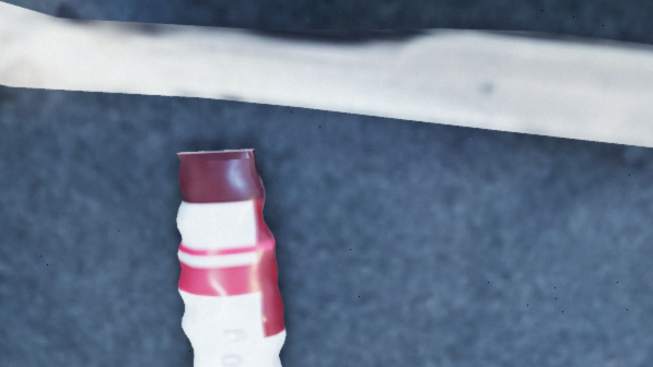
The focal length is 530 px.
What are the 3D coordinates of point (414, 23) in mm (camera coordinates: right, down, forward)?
(34, -61, 213)

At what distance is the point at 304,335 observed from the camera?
0.767ft

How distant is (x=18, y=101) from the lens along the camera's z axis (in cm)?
22.2

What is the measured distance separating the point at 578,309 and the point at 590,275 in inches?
0.63

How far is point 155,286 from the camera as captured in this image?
9.14 inches

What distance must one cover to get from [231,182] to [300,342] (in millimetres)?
79

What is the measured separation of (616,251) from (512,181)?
5.5 cm

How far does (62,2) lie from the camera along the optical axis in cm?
21.6

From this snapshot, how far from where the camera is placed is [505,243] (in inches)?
8.87

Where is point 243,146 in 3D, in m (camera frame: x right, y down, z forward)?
(-0.034, -0.015, 0.222)

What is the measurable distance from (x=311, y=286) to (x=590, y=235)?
0.121 m

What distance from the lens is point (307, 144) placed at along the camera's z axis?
22.1 centimetres

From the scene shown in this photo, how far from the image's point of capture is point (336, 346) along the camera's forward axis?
0.768 ft

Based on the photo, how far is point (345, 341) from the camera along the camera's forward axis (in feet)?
0.767

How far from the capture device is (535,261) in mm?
226

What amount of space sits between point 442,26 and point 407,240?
8.7 centimetres

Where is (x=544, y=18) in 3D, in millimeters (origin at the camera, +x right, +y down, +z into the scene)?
(84, -63, 212)

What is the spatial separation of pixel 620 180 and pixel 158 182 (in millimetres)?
192
